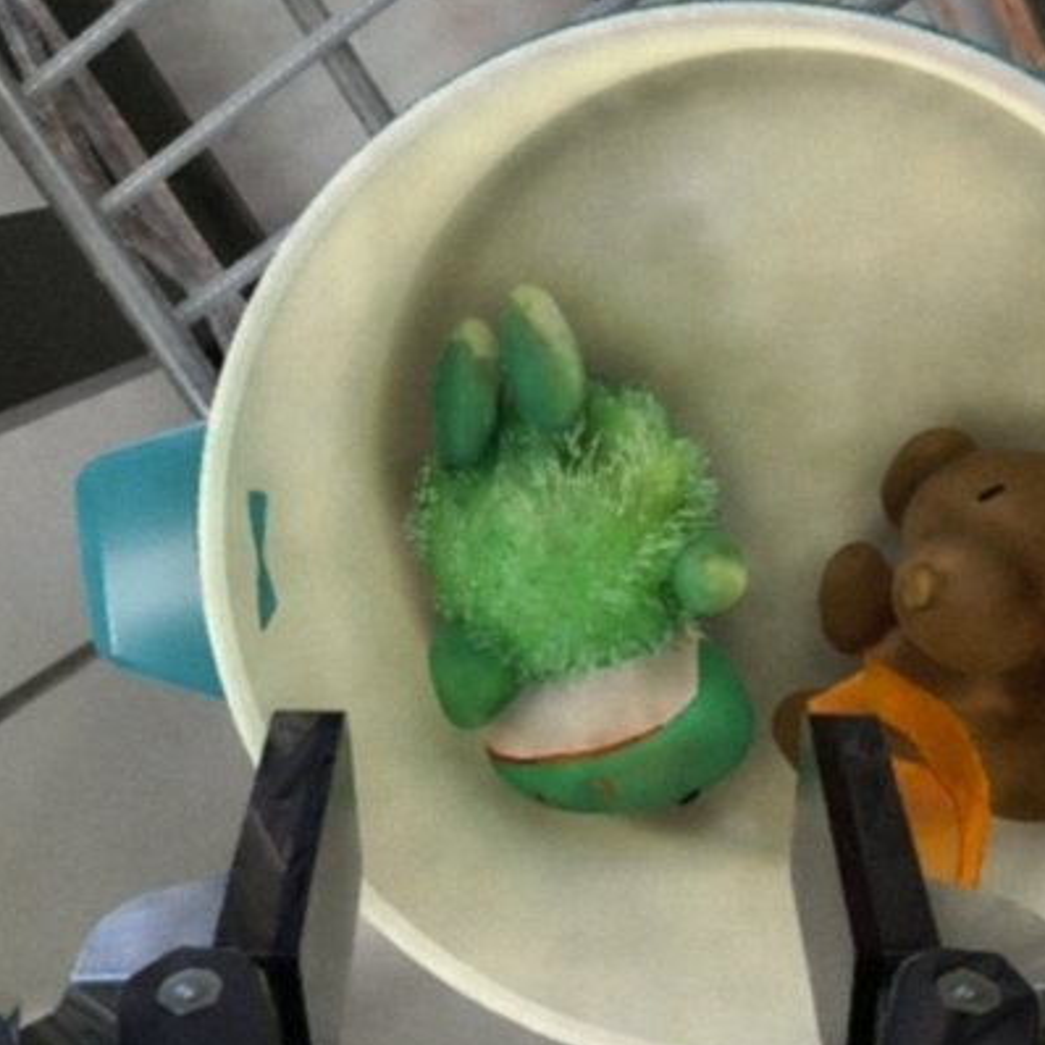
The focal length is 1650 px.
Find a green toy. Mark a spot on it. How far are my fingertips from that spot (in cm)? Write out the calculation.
Where the fingertips would meet: pixel (577, 774), depth ≈ 17.7 cm
Green toy: pixel (586, 555), depth ≈ 21.6 cm
Ahead = object depth − fingertip depth = 21.6 − 17.7 = 3.9 cm
Right of the fingertips ≈ 0.2 cm
Down from the fingertips ≈ -2.5 cm
Total distance = √(ahead² + right² + down²) = √(3.9² + 0.2² + (-2.5)²) = 4.6 cm
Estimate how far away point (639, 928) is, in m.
0.230
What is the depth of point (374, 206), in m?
0.193
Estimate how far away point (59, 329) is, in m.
0.725
